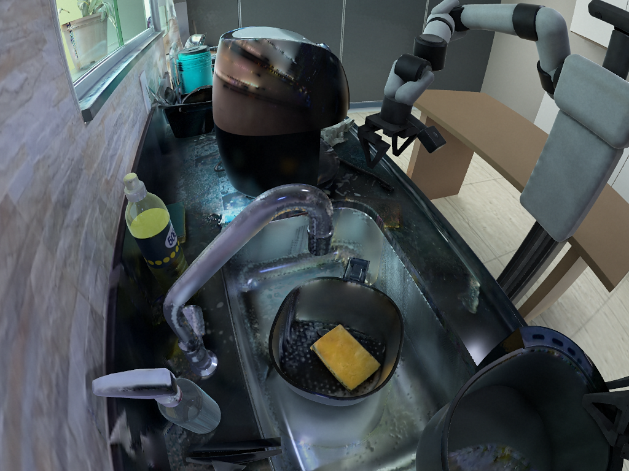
Q1. what depth is the yellow sponge at <350, 371> at
I need it in centimetres. No need to be exact. Answer in a sentence.
A1. The z-distance from the camera to the yellow sponge at <350, 371> is 50 cm.

Q2. what depth is the yellow detergent bottle at <169, 267> at
I need it in centimetres. No need to be exact. Answer in a sentence.
A2. The z-distance from the camera to the yellow detergent bottle at <169, 267> is 37 cm.

Q3. what depth is the chrome tap at <266, 208> at
I need it in centimetres. No need to be exact. Answer in a sentence.
A3. The z-distance from the camera to the chrome tap at <266, 208> is 22 cm.

Q4. what depth is point <412, 448> at
I need it in centimetres. No need to be exact. Answer in a sentence.
A4. The z-distance from the camera to point <412, 448> is 42 cm.

Q5. what depth is point <551, 86> at
I need it in centimetres. No need to be exact. Answer in a sentence.
A5. The z-distance from the camera to point <551, 86> is 49 cm.

Q6. what depth is point <171, 115> at
I need it in centimetres. No need to be exact. Answer in a sentence.
A6. The z-distance from the camera to point <171, 115> is 75 cm.

Q7. Need depth of point <325, 470> from the camera. I need it in centimetres. No need to be exact. Answer in a sentence.
A7. Point <325, 470> has a depth from the camera of 40 cm.

Q8. Find the distance between the yellow sponge at <350, 371> and the yellow detergent bottle at <169, 267>. I need it in centimetres. No need to be exact. Reply in plain English.
A8. Straight-line distance, the yellow sponge at <350, 371> to the yellow detergent bottle at <169, 267>: 35 cm.

